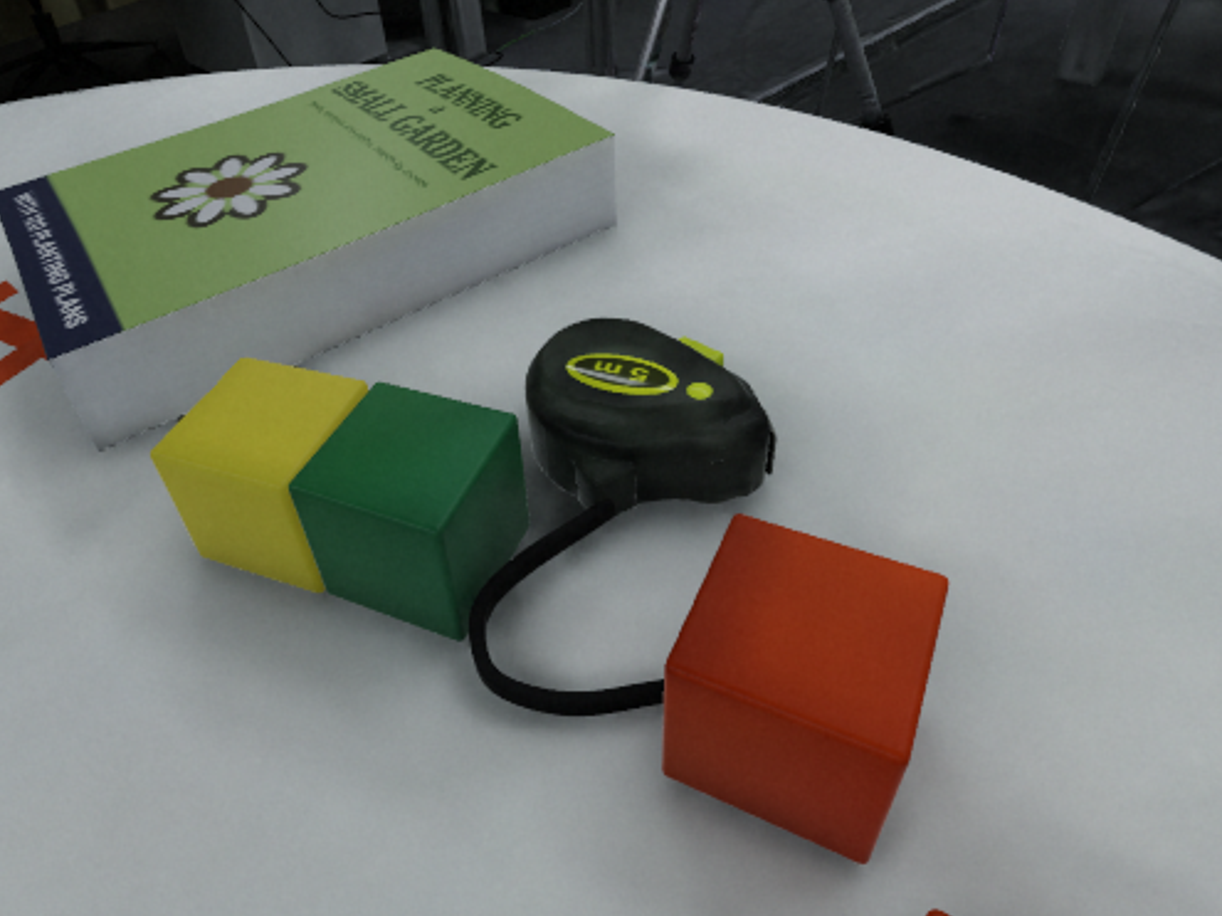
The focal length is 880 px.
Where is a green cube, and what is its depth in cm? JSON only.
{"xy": [401, 514], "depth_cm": 23.2}
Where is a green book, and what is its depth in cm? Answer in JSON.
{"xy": [336, 228], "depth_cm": 36.6}
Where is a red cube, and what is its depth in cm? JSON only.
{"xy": [788, 704], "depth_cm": 18.0}
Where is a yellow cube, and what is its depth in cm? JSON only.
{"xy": [275, 403], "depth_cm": 27.4}
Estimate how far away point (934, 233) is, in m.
0.39
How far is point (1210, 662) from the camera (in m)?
0.23
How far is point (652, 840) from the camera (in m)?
0.21
